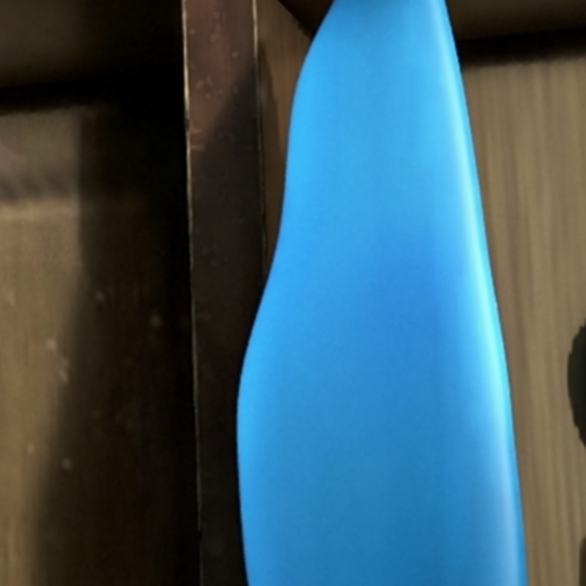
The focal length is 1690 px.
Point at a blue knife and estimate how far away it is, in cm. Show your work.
Location: (377, 127)
Endpoints: (245, 358), (501, 337)
Size in the image = √((501 − 245)² + (358 − 337)²) = 257 px
Real size ≈ 2.4 cm
Depth = focal length × real size ÷ size in the image = 1690 × 2.4 ÷ 257 = 15.8 cm
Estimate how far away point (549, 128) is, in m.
0.226
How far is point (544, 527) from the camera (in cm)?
21.8
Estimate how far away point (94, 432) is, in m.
0.233
